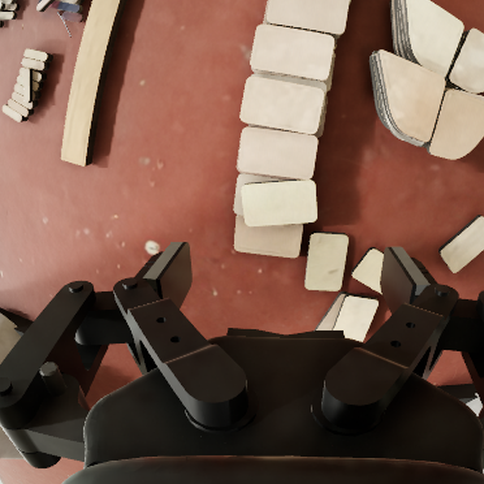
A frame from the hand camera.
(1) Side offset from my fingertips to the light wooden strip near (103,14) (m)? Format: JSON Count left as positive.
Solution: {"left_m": 0.133}
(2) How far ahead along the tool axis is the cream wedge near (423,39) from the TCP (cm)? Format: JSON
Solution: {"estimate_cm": 5.8}
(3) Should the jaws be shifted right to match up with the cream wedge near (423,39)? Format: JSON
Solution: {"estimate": true}
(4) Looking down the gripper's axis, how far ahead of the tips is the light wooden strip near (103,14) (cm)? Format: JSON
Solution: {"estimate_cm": 8.6}
